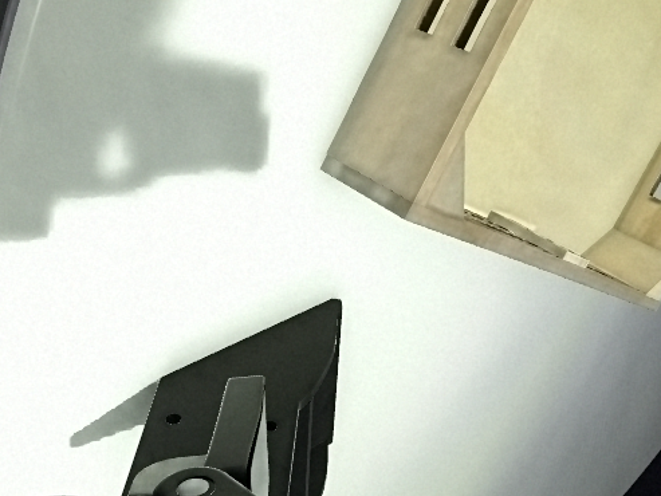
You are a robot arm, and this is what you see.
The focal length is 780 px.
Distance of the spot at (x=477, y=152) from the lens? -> It's about 39.6 centimeters away.
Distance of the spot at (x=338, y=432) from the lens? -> It's about 43.0 centimeters away.
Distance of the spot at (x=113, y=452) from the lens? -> It's about 32.3 centimeters away.
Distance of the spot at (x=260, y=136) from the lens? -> It's about 29.9 centimeters away.
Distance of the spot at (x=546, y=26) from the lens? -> It's about 38.6 centimeters away.
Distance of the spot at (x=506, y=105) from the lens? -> It's about 39.4 centimeters away.
